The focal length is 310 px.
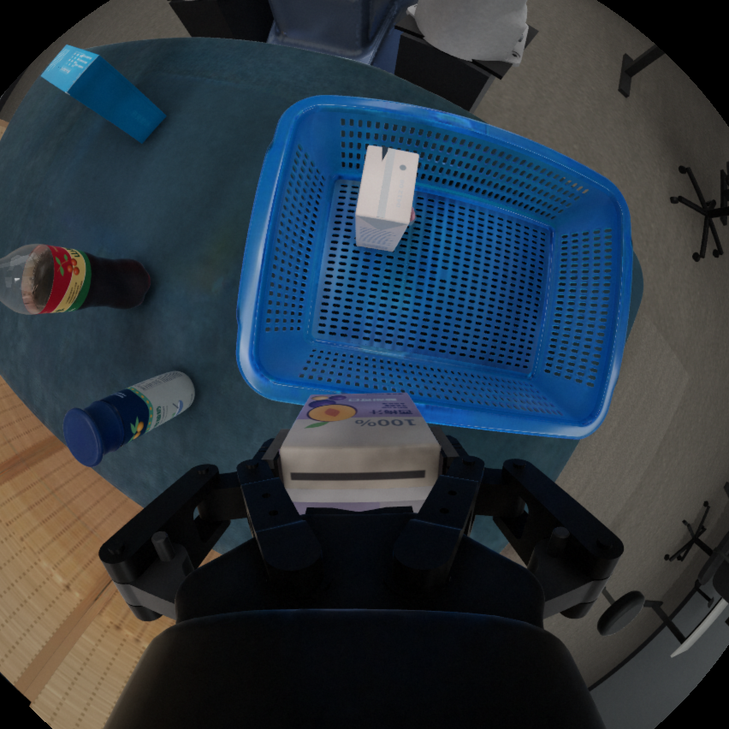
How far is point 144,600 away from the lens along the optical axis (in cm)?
4.9

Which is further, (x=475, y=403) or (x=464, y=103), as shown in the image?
(x=464, y=103)

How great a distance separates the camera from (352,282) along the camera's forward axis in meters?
0.321

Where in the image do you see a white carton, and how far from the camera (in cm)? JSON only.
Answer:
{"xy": [392, 175], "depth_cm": 20.8}

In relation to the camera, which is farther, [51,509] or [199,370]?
[51,509]

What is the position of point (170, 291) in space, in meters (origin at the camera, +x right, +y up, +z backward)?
(-0.231, 0.092, -0.322)

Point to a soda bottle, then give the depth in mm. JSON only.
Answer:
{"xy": [38, 286], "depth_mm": 148}

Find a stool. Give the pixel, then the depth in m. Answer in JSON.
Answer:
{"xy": [633, 599], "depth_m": 0.842}

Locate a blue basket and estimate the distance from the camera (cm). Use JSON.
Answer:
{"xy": [601, 210], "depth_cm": 24.1}

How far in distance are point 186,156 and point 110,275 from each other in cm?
18.5

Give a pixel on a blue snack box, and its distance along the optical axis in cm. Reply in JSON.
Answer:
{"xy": [131, 112], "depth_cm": 22.6}

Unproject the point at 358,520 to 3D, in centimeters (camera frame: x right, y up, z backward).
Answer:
(-0.2, -4.2, -7.7)

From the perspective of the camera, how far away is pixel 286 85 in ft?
0.932

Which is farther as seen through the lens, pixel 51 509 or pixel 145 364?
pixel 51 509

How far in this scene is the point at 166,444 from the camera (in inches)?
13.80

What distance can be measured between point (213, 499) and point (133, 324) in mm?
349

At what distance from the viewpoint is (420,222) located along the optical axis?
0.319 metres

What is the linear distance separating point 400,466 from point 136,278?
0.348 meters

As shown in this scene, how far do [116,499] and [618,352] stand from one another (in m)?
1.350

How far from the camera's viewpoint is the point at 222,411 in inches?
13.60

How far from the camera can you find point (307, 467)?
0.385ft

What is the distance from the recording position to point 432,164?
0.269 meters
